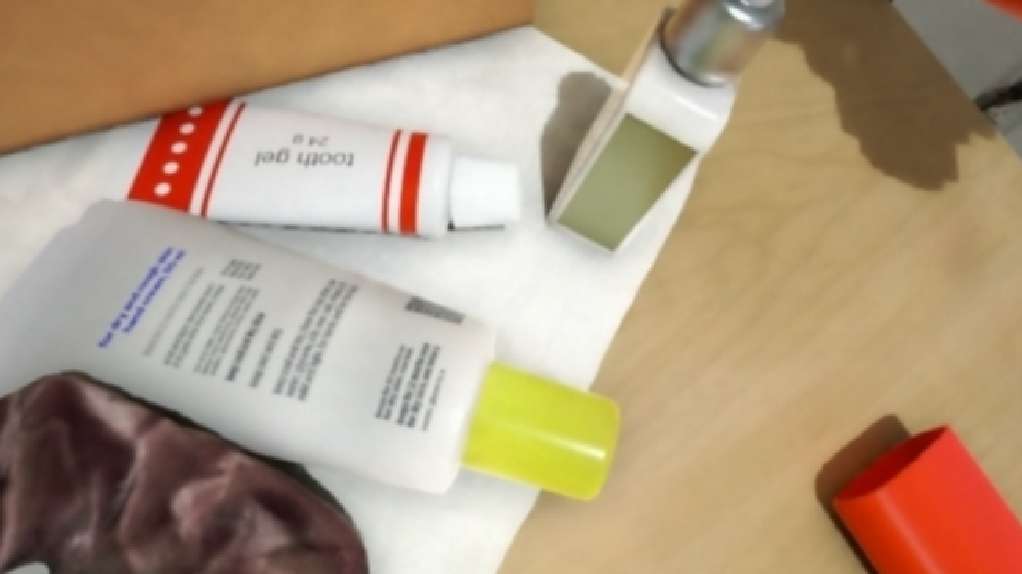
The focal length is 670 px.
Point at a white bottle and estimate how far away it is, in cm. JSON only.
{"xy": [323, 397], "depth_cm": 12.0}
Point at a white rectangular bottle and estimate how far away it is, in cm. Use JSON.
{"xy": [634, 156], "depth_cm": 14.9}
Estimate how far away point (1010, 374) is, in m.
0.221
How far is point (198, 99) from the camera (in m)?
0.158
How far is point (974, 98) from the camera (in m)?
0.963
